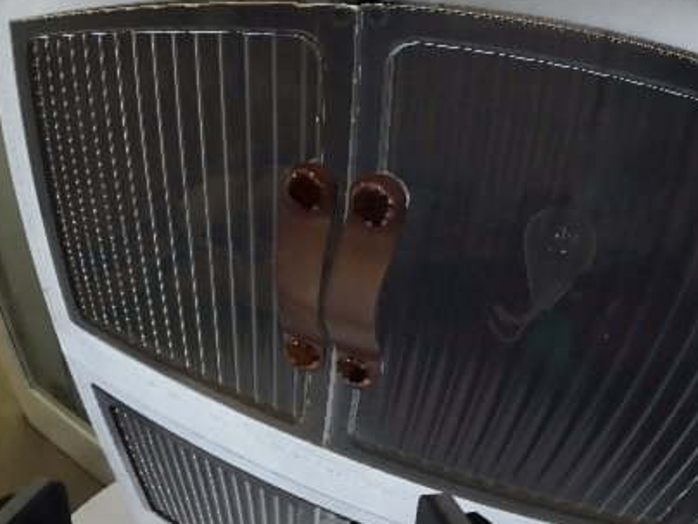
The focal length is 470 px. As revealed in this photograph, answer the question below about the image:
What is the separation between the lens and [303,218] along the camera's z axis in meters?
0.165

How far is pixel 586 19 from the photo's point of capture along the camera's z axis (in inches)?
4.06

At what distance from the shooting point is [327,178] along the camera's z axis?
0.510 ft

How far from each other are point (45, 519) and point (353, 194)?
0.418 ft

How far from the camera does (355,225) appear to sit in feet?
0.521

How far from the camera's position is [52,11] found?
0.546 feet

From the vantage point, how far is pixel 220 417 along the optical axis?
0.847ft

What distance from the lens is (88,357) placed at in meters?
0.300

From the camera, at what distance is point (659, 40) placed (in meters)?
0.097

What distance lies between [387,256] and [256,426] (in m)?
0.143

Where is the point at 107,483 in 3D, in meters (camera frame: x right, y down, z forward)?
(-0.813, 0.804, 1.388)

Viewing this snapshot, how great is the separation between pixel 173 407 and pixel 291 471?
8.6 centimetres

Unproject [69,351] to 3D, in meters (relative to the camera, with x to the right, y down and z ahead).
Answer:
(-0.210, 0.073, 0.313)

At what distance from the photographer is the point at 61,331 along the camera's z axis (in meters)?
0.304

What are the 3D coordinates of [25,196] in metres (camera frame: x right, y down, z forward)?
(-0.201, -0.038, 0.243)
